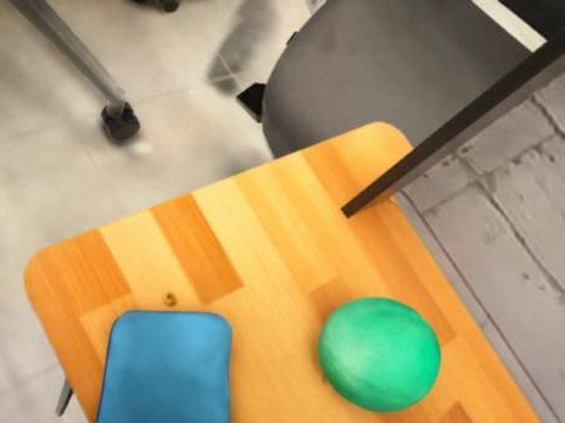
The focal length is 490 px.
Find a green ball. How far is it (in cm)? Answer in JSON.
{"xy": [398, 353], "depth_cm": 23.4}
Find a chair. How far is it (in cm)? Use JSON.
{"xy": [99, 76], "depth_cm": 84.3}
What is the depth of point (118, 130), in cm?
91.3
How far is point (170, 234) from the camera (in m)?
0.281
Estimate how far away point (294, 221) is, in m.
0.317
